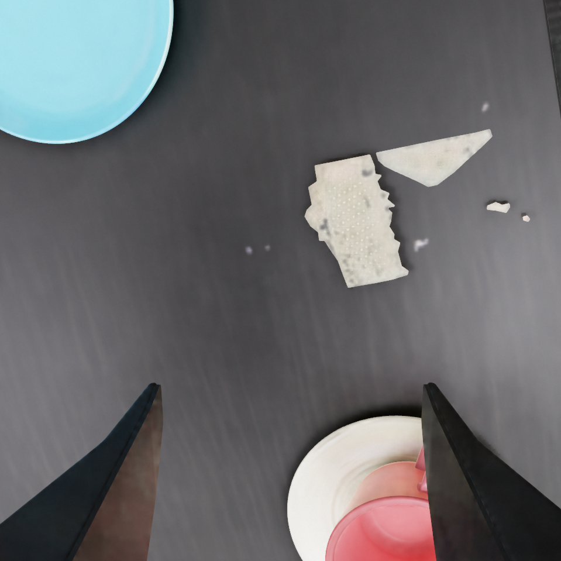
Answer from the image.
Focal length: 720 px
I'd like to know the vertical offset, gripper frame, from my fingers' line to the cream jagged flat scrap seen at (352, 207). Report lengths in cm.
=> up 2.9
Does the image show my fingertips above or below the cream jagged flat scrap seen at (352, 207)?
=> below
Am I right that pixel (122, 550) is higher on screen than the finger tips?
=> no
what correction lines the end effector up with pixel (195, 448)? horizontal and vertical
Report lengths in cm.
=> left 4.3, down 8.1
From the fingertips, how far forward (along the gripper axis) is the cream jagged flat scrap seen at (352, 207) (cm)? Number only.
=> 9.5
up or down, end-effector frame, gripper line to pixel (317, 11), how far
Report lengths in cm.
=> up 9.8
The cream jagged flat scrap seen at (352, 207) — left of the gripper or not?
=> no
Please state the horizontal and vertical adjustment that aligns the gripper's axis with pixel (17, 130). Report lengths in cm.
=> left 10.5, up 5.6
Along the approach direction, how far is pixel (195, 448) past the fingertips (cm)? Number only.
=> 10.6
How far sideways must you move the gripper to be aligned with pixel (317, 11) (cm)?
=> right 0.8
